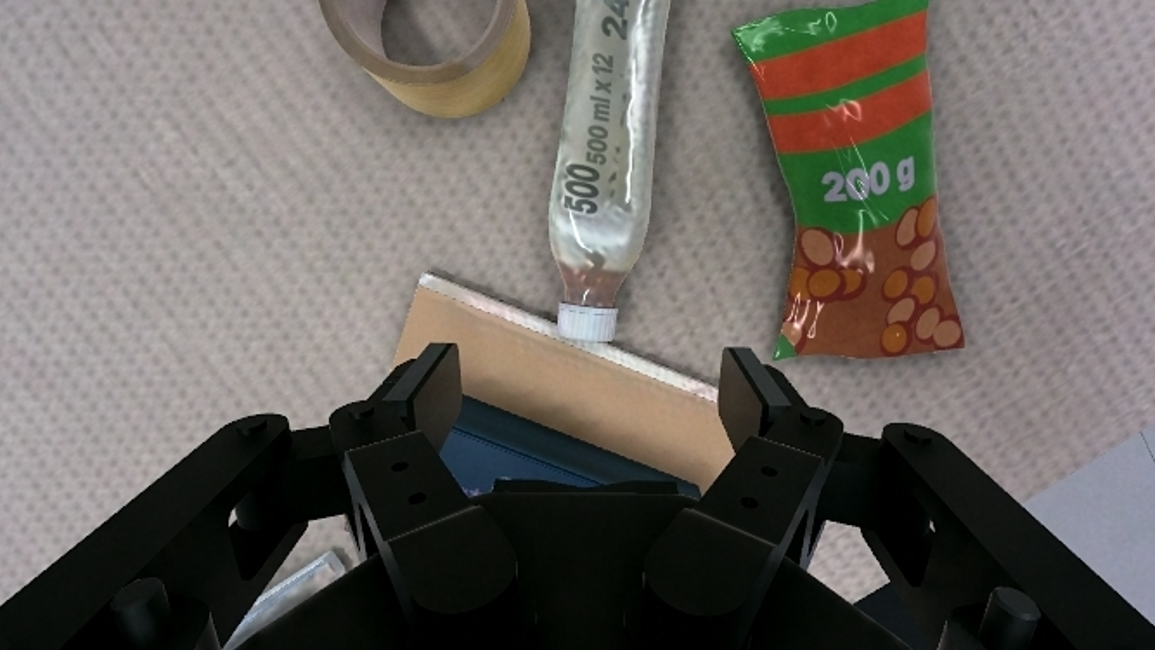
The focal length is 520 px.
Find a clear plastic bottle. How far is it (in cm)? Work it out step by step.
Location: (600, 101)
Edge pixels: (563, 116), (655, 127)
Size in the image = sqrt((655 - 563)**2 + (127 - 116)**2) = 93 px
Physical size ~ 4.5 cm
Distance from the camera = focal length * physical size / size in the image = 520 * 4.5 / 93 = 25.2 cm
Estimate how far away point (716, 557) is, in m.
0.061
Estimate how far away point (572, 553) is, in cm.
7.3
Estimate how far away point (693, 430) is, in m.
0.297
